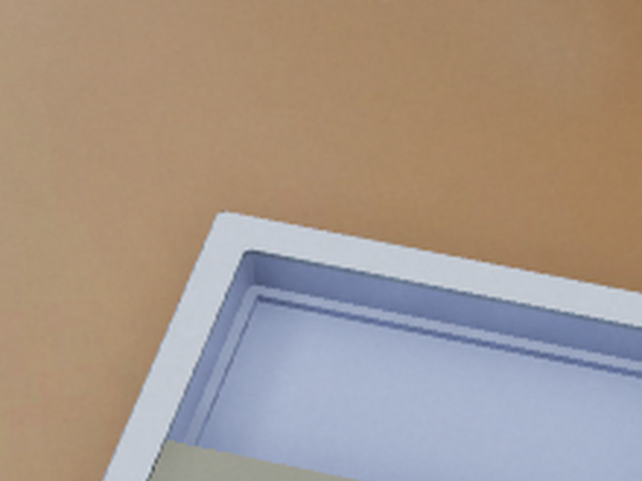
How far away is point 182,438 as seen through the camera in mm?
1209

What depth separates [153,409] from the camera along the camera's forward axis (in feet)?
3.942

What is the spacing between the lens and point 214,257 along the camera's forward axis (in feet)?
4.025

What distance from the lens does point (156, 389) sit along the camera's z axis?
1.205 metres

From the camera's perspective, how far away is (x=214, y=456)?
1.194 metres

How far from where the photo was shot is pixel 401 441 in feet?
3.967

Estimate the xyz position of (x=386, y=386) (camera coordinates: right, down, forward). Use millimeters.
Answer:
(14, 30, 1219)

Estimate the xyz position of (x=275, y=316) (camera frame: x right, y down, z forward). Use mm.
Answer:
(-9, 16, 1233)

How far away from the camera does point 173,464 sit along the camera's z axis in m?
1.194

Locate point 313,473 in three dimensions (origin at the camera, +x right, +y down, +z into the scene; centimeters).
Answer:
(-0.1, 4.7, 119.0)

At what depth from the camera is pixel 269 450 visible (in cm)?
121.0

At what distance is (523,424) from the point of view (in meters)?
1.210
